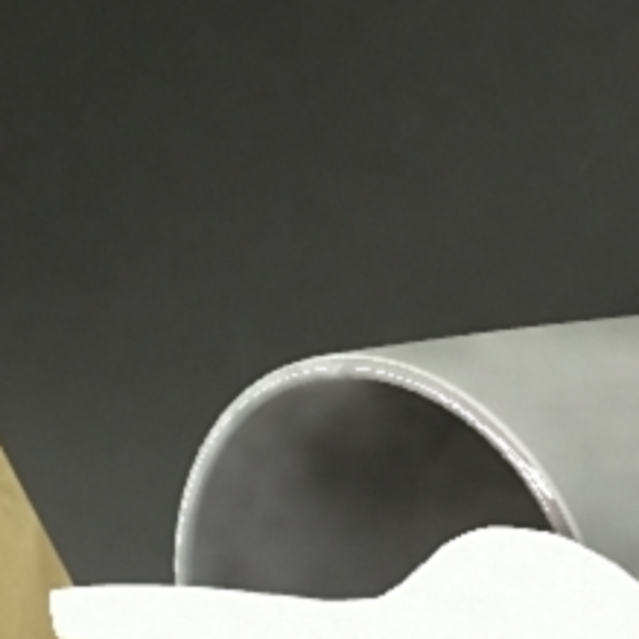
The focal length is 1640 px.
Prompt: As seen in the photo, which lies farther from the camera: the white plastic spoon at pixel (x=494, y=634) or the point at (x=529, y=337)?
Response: point at (x=529, y=337)

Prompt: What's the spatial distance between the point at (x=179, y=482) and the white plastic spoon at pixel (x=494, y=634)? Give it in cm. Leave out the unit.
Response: 23.6

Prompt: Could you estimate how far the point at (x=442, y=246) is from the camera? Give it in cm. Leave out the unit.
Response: 39.2

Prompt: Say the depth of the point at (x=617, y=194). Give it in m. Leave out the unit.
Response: 0.360

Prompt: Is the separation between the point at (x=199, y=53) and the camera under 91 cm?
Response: Yes

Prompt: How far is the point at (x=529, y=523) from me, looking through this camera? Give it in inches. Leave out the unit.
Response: 13.5

